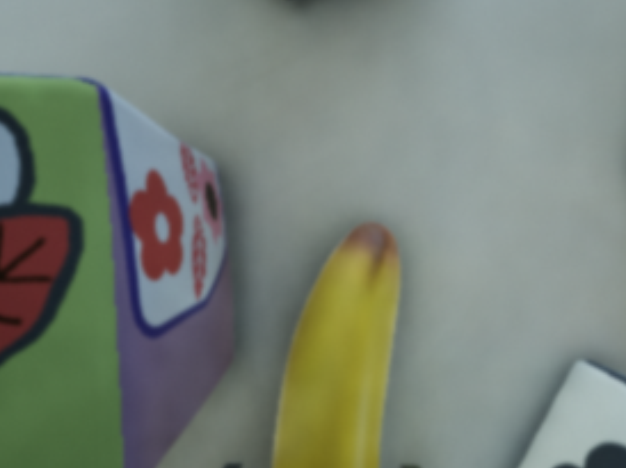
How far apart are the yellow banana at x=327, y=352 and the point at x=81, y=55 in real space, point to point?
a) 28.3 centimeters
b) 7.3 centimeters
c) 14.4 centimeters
c) 14.4 centimeters
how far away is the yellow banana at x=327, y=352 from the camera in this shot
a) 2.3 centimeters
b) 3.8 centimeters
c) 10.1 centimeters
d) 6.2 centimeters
c) 10.1 centimeters
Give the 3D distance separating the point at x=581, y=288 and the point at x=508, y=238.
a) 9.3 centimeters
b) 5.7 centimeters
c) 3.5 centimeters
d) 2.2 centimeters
c) 3.5 centimeters
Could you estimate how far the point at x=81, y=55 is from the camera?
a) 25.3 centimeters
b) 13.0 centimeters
b) 13.0 centimeters
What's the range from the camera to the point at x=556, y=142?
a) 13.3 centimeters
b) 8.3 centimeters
a) 13.3 centimeters
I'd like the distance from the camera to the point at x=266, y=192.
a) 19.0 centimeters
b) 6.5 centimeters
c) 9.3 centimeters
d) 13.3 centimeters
d) 13.3 centimeters
